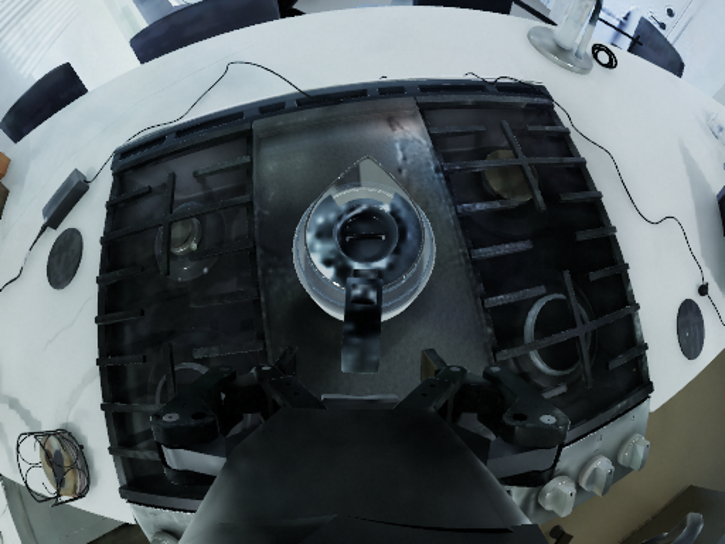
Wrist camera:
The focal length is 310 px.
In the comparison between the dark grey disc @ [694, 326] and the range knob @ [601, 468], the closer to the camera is the range knob.
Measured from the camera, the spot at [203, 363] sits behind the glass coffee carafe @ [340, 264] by 5 in.
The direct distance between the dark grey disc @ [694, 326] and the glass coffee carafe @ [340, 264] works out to 24 in.
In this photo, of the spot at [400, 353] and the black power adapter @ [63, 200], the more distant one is the black power adapter @ [63, 200].
